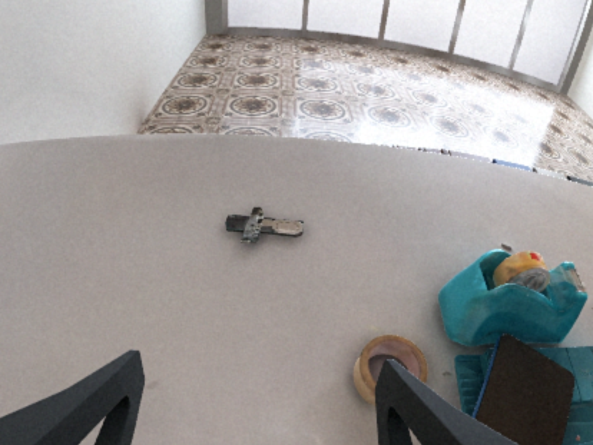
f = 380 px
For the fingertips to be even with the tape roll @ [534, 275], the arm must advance 10.5 centimeters.
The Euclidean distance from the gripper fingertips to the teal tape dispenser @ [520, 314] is 21.3 centimeters.
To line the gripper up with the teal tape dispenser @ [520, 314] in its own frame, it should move 17.9 centimeters to the right and 5.1 centimeters down.
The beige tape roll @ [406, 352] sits 15.5 centimeters from the gripper's fingertips.
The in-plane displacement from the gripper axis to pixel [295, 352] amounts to 1.9 centimeters to the right and 8.4 centimeters down.
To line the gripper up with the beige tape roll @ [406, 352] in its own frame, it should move 9.2 centimeters to the right and 7.8 centimeters down.
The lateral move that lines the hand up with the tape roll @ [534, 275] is 18.1 centimeters to the right.
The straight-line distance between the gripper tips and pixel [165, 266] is 19.6 centimeters.
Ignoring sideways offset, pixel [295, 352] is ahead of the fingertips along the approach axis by 10.6 centimeters.
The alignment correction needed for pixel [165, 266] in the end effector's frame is 8.3 centimeters to the left and 5.6 centimeters down.
